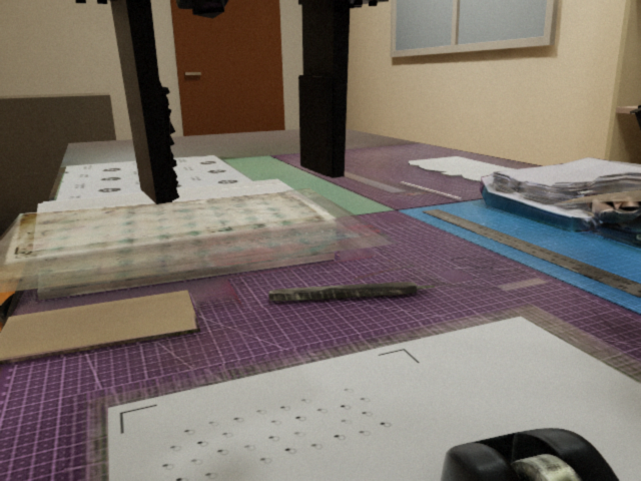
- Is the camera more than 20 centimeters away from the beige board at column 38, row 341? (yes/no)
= Yes
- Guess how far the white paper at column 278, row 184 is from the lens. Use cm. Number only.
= 72
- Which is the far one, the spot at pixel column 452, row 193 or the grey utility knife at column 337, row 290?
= spot at pixel column 452, row 193
